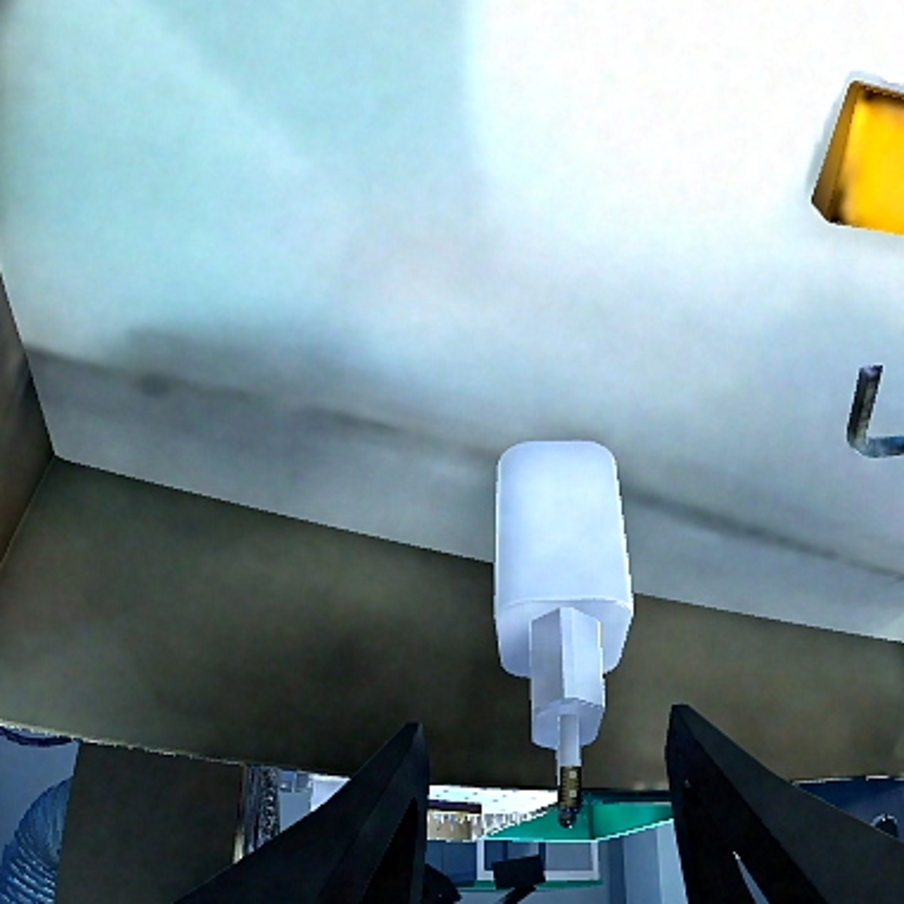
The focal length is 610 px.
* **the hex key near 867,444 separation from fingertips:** 10.0 centimetres
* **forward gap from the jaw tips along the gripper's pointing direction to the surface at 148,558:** 3.6 centimetres
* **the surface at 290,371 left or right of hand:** Left
